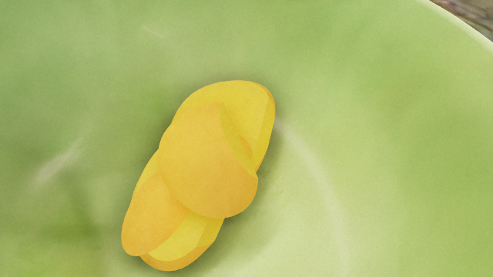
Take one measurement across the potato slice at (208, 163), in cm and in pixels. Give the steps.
Physical size ~ 2.9 cm
Edges: (165, 183), (244, 147)
Size in the image = sqrt((244 - 165)**2 + (183 - 147)**2) = 87 px
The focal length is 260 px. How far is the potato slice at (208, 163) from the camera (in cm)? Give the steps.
Distance from the camera = focal length * physical size / size in the image = 260 * 2.9 / 87 = 8.7 cm
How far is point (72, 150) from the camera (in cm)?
9.9
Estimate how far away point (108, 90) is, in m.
0.11
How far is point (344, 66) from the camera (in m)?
0.09
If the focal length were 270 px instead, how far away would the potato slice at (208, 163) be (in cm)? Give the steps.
Distance from the camera = focal length * physical size / size in the image = 270 * 2.9 / 87 = 9.0 cm
